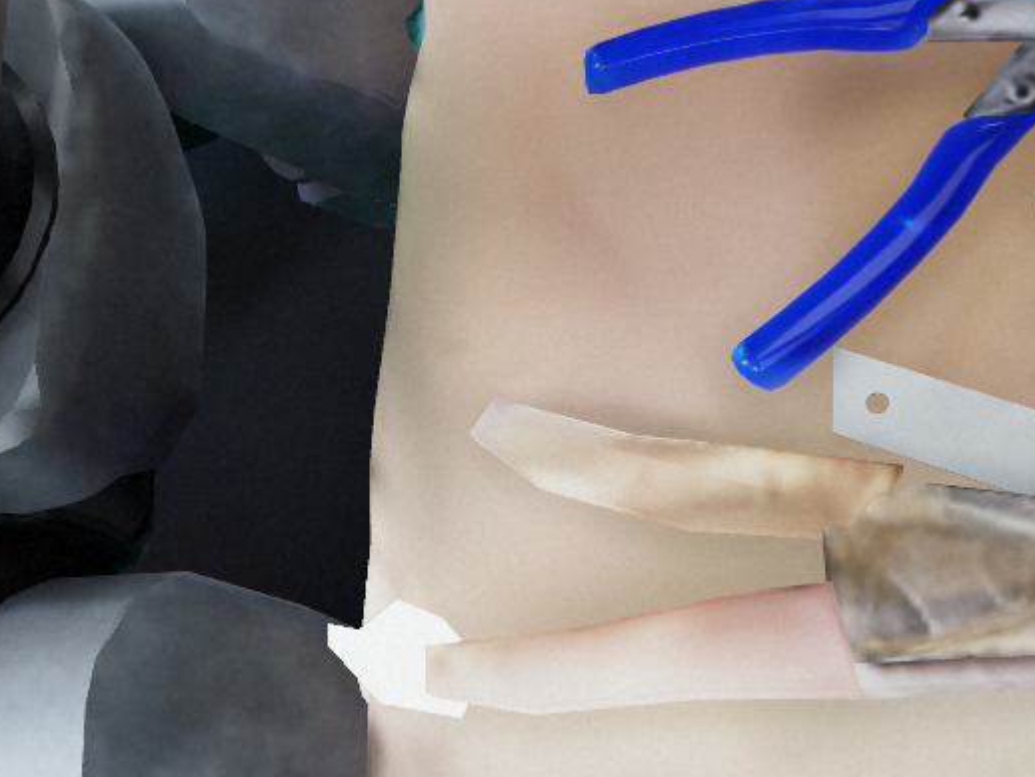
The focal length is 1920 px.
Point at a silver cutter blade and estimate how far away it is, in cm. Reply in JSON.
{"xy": [1004, 432], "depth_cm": 36.8}
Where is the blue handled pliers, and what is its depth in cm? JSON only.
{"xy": [844, 308], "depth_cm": 37.5}
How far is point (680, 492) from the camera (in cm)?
37.0
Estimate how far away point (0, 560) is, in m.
0.472
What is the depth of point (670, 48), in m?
0.405
